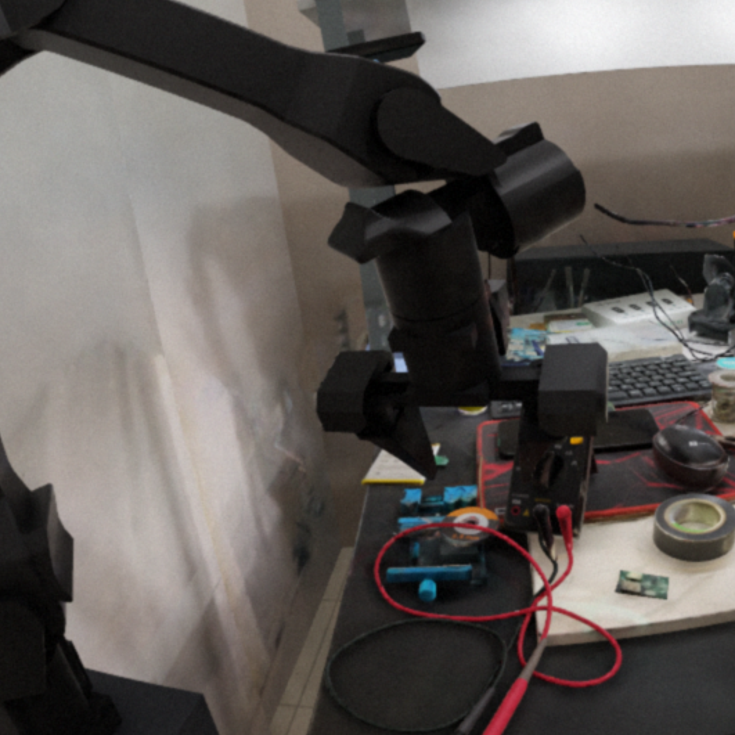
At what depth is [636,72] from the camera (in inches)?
51.21

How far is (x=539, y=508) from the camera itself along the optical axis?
45.1 cm

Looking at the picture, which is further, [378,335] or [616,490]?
[378,335]

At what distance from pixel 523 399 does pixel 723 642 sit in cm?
21.2

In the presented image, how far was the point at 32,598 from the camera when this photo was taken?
253mm

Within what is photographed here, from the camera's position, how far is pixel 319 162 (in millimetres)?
311

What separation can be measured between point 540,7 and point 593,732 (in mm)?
806

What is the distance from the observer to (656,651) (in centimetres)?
34.3

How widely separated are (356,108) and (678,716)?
14.51 inches

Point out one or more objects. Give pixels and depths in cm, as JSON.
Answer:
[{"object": "black electrical tape roll", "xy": [701, 505], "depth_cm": 44.0}, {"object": "blue black board holder", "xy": [431, 554], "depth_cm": 48.4}, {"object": "black computer mouse", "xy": [673, 443], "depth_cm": 50.5}]

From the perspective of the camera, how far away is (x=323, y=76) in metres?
0.27

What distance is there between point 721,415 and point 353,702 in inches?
18.87

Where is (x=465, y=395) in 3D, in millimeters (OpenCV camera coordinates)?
(57, 16, 356)

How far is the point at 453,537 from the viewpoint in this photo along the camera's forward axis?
0.47 m

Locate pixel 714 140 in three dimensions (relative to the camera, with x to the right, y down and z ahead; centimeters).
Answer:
(87.5, -54.1, 131.6)

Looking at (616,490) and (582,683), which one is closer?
(582,683)

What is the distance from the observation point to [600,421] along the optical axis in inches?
13.26
